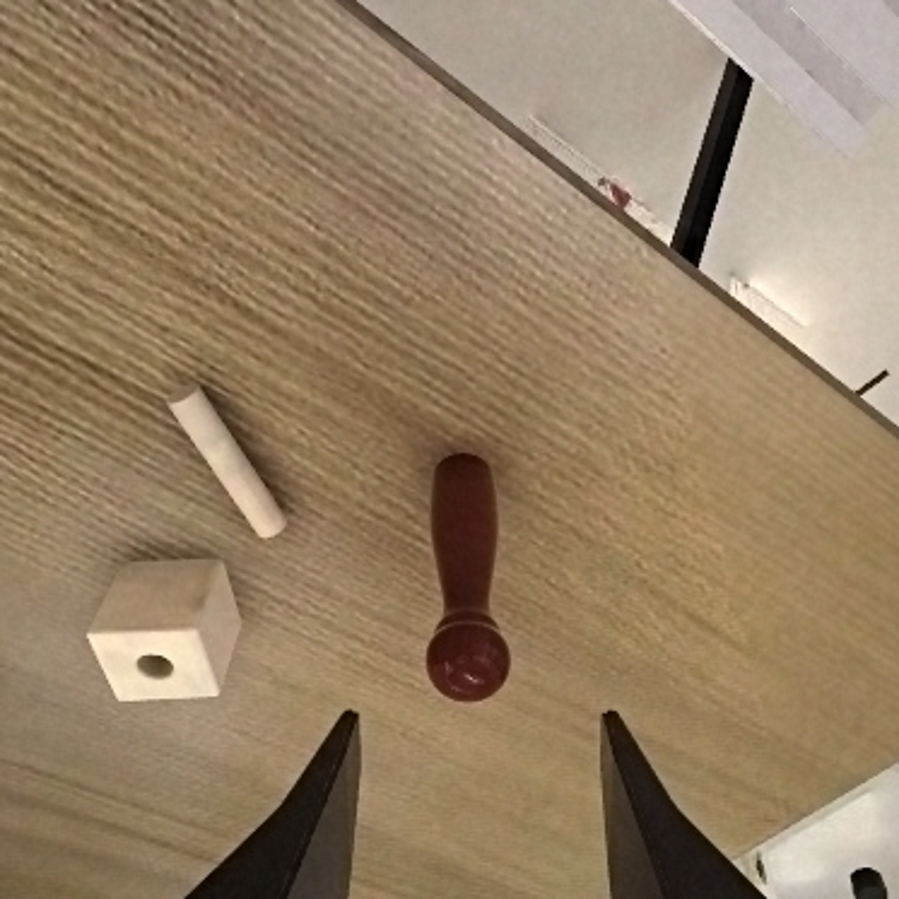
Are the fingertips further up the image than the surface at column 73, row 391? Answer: no
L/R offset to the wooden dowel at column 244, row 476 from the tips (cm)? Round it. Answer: left 6 cm
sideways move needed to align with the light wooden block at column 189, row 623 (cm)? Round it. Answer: left 8 cm
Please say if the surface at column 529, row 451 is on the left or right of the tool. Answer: right
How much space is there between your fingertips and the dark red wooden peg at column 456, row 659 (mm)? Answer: 21 mm
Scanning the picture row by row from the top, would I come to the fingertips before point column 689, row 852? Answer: yes
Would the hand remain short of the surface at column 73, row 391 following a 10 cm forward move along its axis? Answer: no
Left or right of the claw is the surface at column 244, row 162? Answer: left
